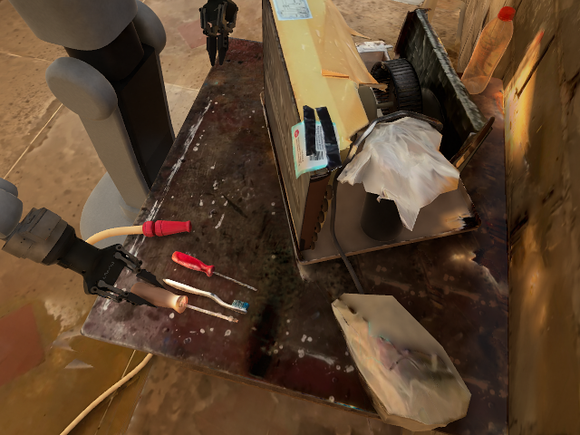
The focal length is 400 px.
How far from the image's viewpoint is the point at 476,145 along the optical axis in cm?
59.8

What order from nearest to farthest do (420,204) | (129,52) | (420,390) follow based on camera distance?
(420,204) → (420,390) → (129,52)

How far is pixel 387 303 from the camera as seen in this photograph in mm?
692

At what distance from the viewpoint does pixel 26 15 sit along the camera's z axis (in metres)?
0.734

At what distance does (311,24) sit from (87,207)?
1.152 meters

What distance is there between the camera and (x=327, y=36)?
65.2cm

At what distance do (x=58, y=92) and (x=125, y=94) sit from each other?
131 millimetres

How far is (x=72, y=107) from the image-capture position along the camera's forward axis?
0.863 m

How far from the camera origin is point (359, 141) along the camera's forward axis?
572 millimetres

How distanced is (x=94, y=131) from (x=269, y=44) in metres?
0.531

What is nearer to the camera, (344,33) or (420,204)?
(420,204)

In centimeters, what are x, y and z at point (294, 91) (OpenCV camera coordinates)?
(0.7, -18.7, 59.1)

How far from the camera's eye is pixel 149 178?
118.0 centimetres

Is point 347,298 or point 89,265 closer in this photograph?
point 89,265

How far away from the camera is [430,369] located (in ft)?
2.051

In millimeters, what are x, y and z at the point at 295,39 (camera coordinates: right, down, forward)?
(9, -287, 638)

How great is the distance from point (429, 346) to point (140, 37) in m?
0.893
